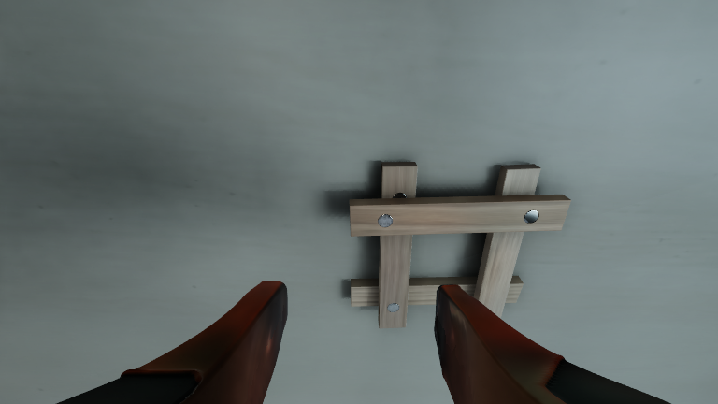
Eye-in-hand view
Between the brown wooden stick near (464, 210) and the spot at (108, 298), the one closer to the camera is the brown wooden stick near (464, 210).
Between the spot at (215, 278) and the spot at (196, 35), the one closer to the camera is the spot at (196, 35).
Between the spot at (567, 264) and the spot at (683, 30), the one closer to the camera is the spot at (683, 30).
In this image, the depth of the spot at (201, 236) is roughly 18 cm.
From the lens, the spot at (624, 153) is about 16 cm away.
